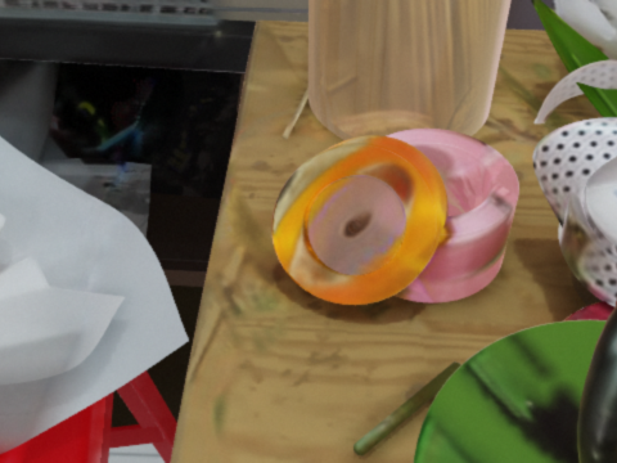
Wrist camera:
The distance from the camera to the green stem offcut seen at (387,428) is 29.0 cm.
Between the orange ribbon roll seen at (332,223) and pixel (98,455), the more distant from the lens is pixel (98,455).
Depth comparison of pixel (359,288) and pixel (68,353): the farther is pixel (68,353).
From the viewpoint of this photo, pixel (323,194) is 31.7 cm away.
The camera is separated from pixel (45,329) by 59.8 cm.
